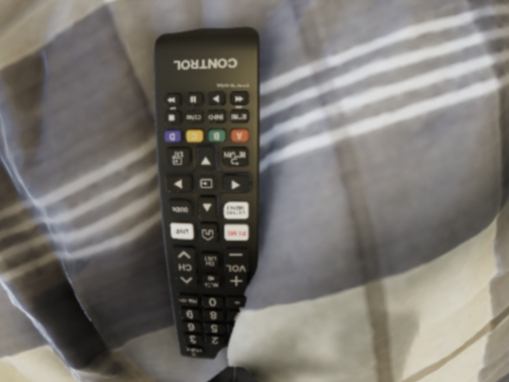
Looking at this photo, what's the depth of the spot at pixel (128,369) in millimeters? It's about 172 mm away.
I need the distance between the fingertips and the spot at pixel (56,259). (in millimeters) 115 mm, roughly.
Does reaching the spot at pixel (128,369) mean moving the hand left or right? My answer: left.
If the hand keeps moving straight where it points, how far until the fingertips are level with the spot at pixel (122,358) in millimeters? Estimated 20 mm.
How far must the arm move sideways so the gripper is aligned with the spot at pixel (122,358) in millimeters? For the spot at pixel (122,358): 71 mm to the left.
